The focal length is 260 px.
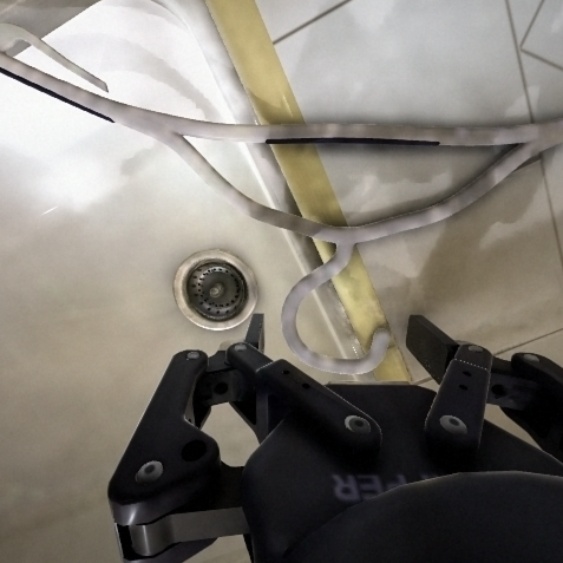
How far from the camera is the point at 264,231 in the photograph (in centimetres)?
32.2

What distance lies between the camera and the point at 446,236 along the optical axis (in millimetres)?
153

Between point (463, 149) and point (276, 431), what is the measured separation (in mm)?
164

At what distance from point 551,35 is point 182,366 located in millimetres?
228

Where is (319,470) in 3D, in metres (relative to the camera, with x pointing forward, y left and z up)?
(0.065, -0.009, -0.045)

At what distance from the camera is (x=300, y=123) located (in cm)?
13.7

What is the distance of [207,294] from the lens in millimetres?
378

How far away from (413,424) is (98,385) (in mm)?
452

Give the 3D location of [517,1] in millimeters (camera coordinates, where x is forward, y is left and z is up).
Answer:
(121, -112, 133)

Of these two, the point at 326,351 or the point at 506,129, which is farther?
the point at 326,351

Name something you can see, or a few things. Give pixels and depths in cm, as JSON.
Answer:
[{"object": "sink drain strainer", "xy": [204, 289], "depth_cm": 37.6}]

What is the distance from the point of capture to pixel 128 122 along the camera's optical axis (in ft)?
0.431

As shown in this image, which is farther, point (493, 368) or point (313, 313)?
point (313, 313)

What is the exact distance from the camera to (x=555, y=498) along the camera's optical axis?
34 mm

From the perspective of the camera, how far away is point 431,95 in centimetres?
13.2

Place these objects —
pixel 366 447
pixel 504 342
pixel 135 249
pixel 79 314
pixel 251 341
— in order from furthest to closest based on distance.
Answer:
pixel 79 314, pixel 135 249, pixel 504 342, pixel 251 341, pixel 366 447

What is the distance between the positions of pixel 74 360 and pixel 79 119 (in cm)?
31.8

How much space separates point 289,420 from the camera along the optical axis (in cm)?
8.0
